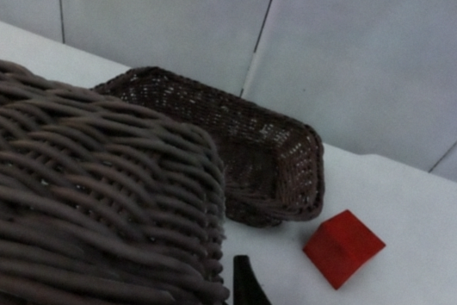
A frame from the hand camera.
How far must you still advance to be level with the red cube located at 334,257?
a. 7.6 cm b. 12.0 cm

b

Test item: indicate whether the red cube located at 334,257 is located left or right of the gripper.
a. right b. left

a

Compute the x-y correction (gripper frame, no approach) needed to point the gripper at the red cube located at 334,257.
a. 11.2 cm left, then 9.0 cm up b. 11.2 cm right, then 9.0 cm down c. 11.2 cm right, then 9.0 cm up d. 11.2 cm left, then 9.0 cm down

b

